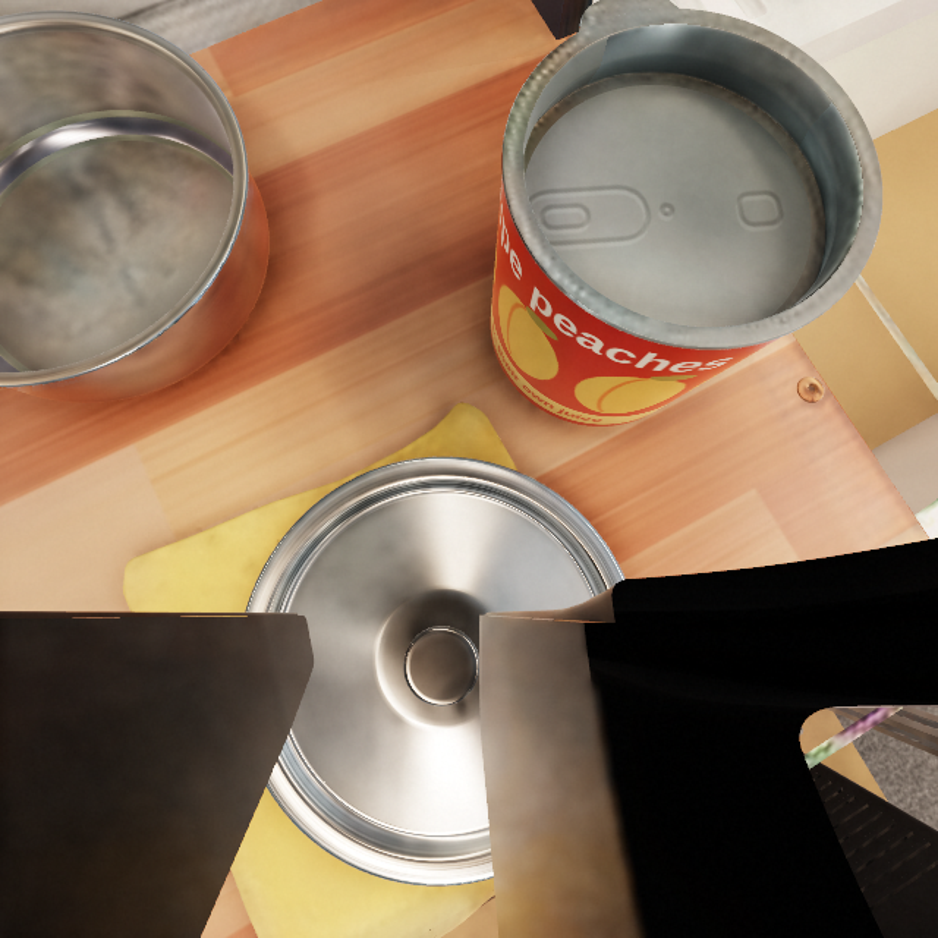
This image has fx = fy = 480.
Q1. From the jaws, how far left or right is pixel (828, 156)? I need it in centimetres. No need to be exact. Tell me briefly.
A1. 8 centimetres to the right, roughly.

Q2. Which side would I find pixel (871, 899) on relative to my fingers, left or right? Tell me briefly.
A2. My answer: right.

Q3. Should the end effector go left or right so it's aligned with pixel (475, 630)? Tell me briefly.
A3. Looks like right.

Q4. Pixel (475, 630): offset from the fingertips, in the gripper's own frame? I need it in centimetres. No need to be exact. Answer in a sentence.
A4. Move 1 centimetre to the right, 2 centimetres down and 2 centimetres forward.

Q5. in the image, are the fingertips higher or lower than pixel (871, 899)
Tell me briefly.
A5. The fingertips are higher in the image.

